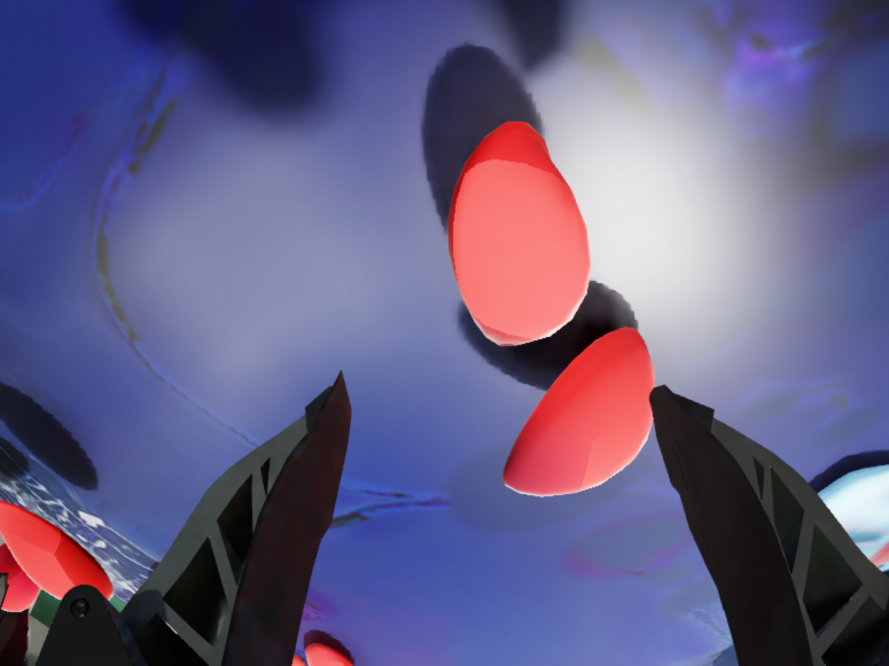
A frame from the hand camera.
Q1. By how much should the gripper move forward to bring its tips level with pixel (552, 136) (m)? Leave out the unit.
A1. 0.089

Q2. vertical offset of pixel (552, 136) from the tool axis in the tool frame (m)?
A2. 0.028 up

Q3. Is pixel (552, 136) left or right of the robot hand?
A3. right

